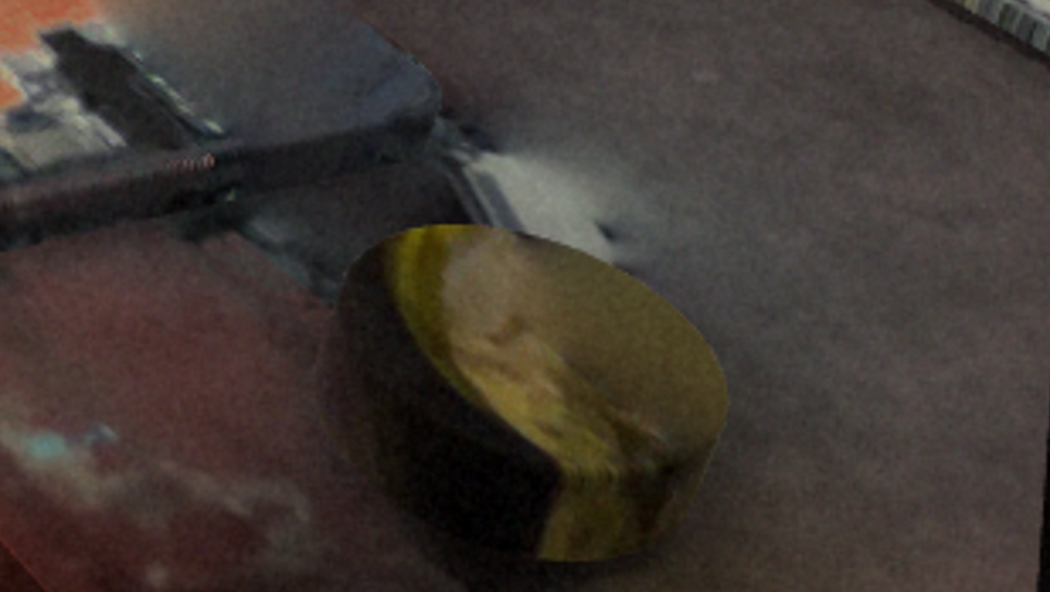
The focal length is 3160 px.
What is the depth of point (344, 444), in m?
0.283
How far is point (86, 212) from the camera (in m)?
0.300
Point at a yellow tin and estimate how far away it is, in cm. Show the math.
Position in the image: (450, 389)
Edges: (326, 329), (713, 458)
Size in the image = √((713 − 326)² + (458 − 329)²) = 408 px
Physical size ≈ 3.7 cm
Distance = focal length × physical size / size in the image = 3160 × 3.7 / 408 = 28.7 cm
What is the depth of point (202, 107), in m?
0.316
